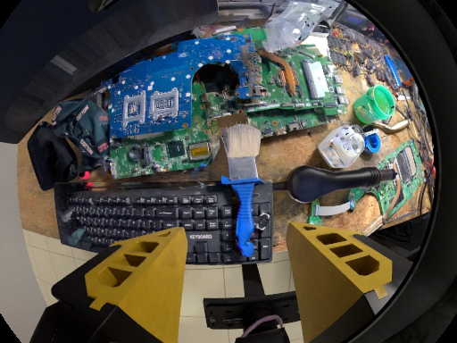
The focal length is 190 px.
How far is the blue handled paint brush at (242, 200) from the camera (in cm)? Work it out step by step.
True size ≈ 19.5 cm
Opposite edges: (242, 124), (242, 255)
Apparent size = 255 − 124 = 131 px
Distance = focal length × true size ÷ apparent size = 190 × 19.5 ÷ 131 = 28.3 cm
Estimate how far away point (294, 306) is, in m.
0.280
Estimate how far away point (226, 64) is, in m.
0.277
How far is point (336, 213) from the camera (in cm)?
28.0
